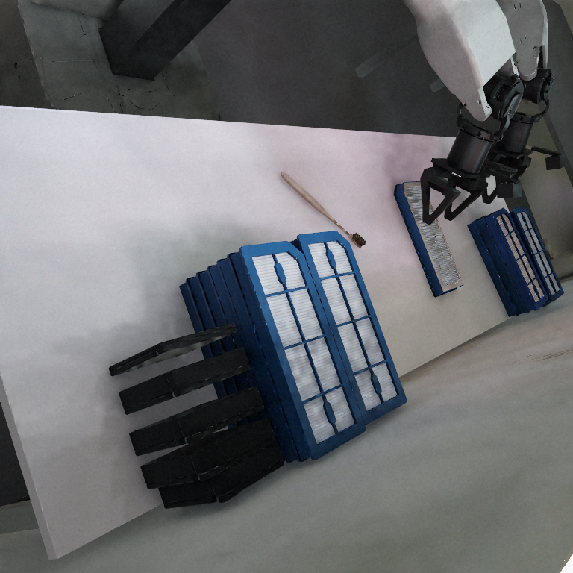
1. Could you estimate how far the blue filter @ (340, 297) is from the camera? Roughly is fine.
Roughly 26 inches.
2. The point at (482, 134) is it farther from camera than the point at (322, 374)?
Yes.
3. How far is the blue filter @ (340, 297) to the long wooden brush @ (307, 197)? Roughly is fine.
Roughly 9 inches.
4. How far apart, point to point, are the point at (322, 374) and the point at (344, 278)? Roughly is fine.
Roughly 5 inches.
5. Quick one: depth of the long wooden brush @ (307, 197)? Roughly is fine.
Roughly 33 inches.
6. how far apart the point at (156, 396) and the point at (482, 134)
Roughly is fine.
Roughly 27 inches.
